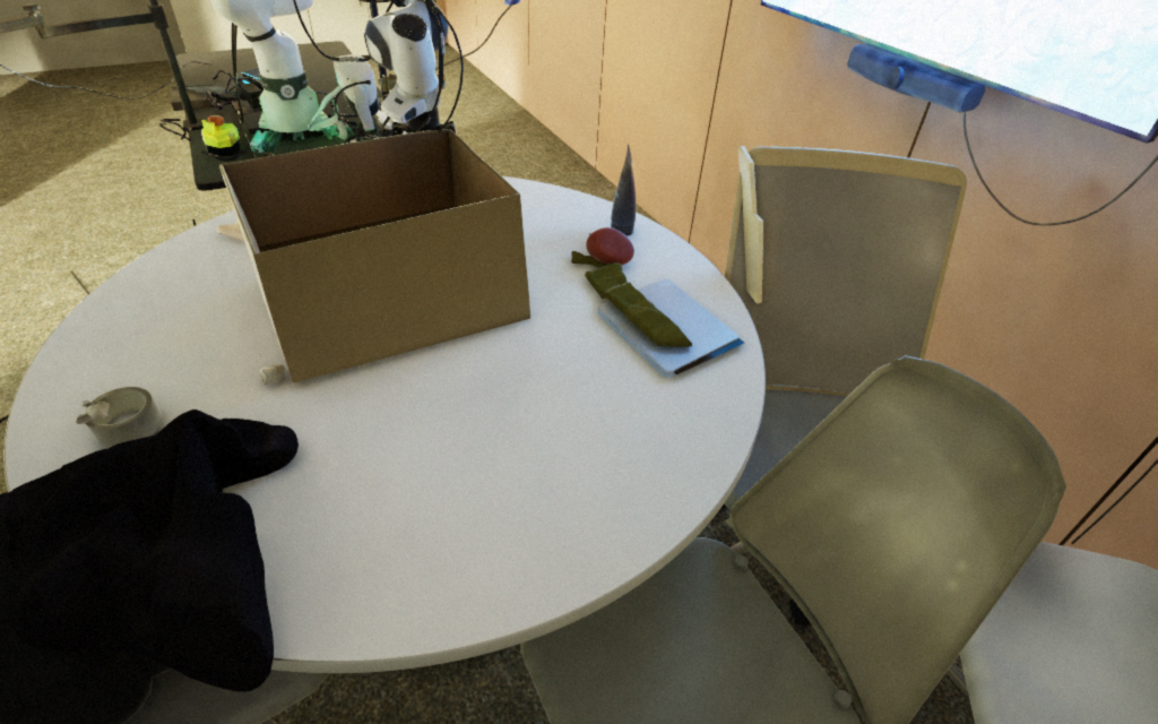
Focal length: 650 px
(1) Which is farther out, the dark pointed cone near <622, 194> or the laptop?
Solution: the dark pointed cone
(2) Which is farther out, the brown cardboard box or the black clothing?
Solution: the brown cardboard box
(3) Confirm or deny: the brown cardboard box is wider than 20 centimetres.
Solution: yes
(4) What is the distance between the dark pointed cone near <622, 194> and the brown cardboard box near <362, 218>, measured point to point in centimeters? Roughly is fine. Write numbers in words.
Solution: fifty-nine centimetres
